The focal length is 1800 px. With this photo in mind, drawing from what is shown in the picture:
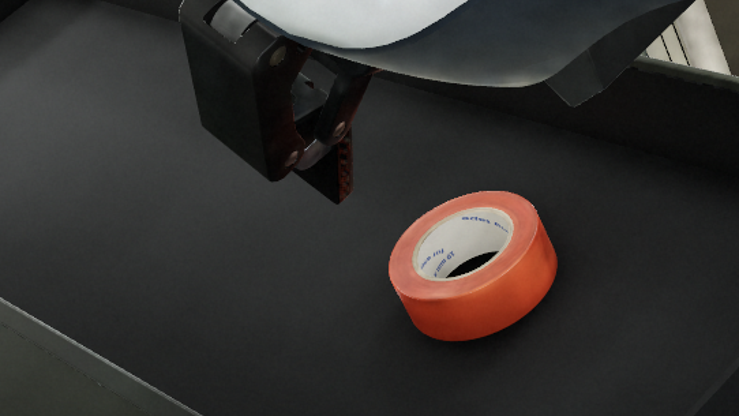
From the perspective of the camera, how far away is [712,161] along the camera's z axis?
23.44 inches

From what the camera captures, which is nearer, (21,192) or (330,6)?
(330,6)

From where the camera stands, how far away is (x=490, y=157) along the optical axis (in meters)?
0.660

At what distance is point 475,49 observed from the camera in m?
0.236

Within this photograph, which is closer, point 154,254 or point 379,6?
point 379,6

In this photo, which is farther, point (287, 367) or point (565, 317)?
point (287, 367)

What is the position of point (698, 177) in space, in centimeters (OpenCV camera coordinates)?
(11.0, -1.0, 60.0)

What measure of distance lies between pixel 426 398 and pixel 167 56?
314 millimetres

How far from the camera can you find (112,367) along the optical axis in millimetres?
494

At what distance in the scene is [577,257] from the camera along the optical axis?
1.948 feet

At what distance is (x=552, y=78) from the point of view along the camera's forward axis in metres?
0.361

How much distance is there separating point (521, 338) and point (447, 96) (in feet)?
0.512

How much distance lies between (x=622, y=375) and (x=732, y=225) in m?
0.068

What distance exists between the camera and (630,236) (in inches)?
23.25

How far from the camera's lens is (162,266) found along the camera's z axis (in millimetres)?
695

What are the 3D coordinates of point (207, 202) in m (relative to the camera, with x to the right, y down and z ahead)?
(-0.065, -0.002, 0.718)

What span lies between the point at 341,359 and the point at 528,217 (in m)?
0.080
